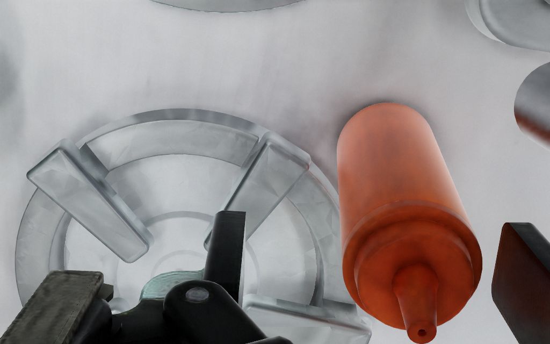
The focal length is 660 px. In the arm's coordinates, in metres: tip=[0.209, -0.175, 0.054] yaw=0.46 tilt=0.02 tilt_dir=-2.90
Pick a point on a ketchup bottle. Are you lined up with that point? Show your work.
Ketchup bottle: pixel (375, 144)
Where the gripper would land: (341, 144)
Error right in the picture ≈ 0.006 m
Error up in the picture ≈ 0.014 m
Picture right, in the arm's axes = (cos(yaw), sin(yaw)) = (cos(0.46), sin(0.46)) = (0.896, 0.444)
Picture up, in the arm's axes = (-sin(yaw), cos(yaw)) = (-0.444, 0.896)
Move = error right · picture right + error up · picture up = 0.006 · (0.896, 0.444) + 0.014 · (-0.444, 0.896) = (-0.001, 0.015) m
Target = tip + move = (0.209, -0.175) + (-0.001, 0.015) = (0.208, -0.160) m
Length of the move = √((-0.001)² + 0.015²) = 0.015 m
Lined up (within 0.02 m)? 0.015 < 0.02, so yes
